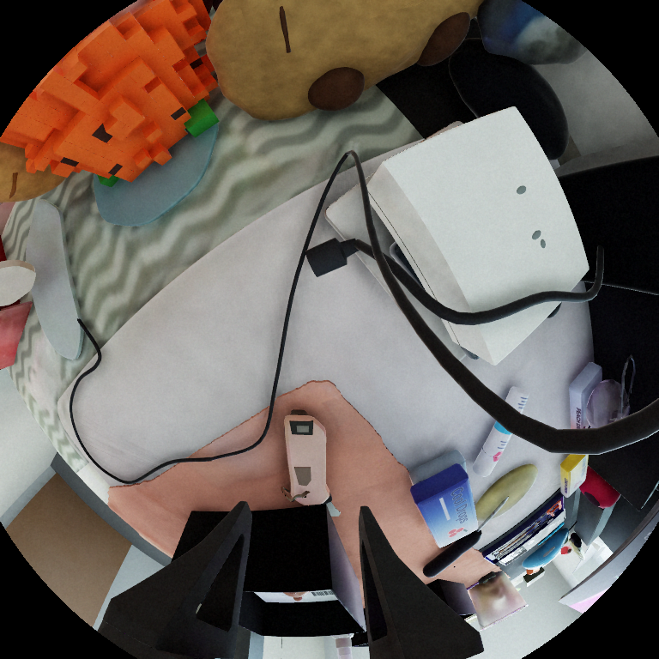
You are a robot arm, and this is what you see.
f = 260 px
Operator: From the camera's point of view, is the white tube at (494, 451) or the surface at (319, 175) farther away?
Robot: the white tube at (494, 451)
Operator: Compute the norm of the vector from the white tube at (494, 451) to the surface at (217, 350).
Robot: 0.192 m
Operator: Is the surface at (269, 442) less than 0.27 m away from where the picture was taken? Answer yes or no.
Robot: yes
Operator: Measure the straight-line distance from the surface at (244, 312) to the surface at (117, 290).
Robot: 0.087 m
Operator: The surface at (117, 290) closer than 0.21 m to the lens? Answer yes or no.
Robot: yes
